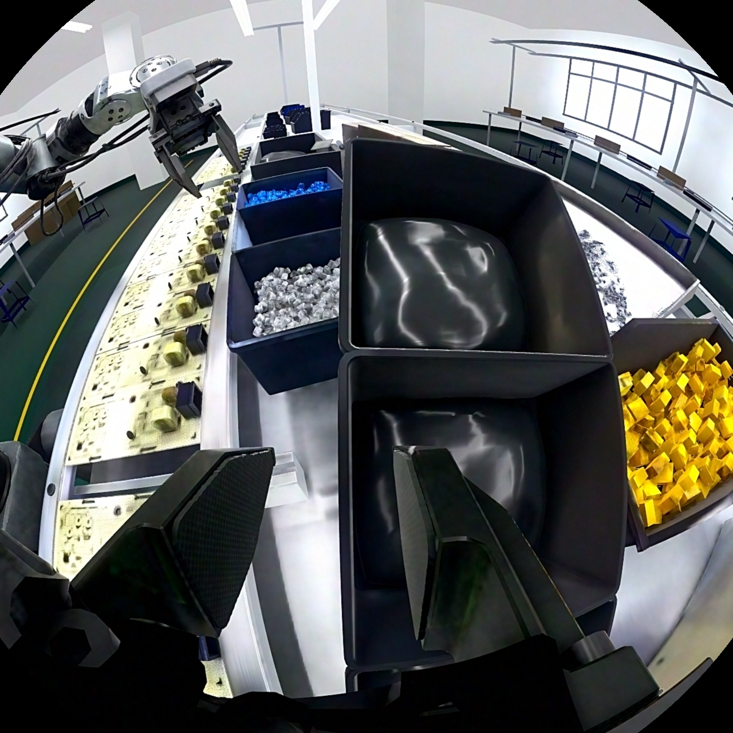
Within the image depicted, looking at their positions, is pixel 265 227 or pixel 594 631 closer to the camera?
pixel 594 631

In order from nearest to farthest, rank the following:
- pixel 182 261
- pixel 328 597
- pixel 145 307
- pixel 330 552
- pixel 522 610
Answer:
pixel 522 610
pixel 328 597
pixel 330 552
pixel 145 307
pixel 182 261

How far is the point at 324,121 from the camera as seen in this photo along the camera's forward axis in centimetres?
139.2

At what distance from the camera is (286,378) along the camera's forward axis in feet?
0.67

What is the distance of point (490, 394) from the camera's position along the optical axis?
0.15 metres

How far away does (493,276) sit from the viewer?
0.16m

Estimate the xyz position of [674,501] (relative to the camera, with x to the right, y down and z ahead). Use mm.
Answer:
(206, 90, 123)

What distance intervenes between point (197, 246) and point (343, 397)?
1.201 feet

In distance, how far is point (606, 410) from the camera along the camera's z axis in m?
0.11

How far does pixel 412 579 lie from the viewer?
0.05 m

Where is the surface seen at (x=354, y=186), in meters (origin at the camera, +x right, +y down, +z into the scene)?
(-0.007, -0.104, 0.161)

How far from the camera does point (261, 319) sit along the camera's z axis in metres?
0.21

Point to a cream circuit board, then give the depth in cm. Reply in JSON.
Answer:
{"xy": [173, 382], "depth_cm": 22.5}

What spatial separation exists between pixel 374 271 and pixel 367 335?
3.5 cm

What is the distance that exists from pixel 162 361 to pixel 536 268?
0.30m

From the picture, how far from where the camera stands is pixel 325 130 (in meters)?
1.40

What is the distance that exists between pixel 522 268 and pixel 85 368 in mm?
406

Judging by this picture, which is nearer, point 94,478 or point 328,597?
point 328,597
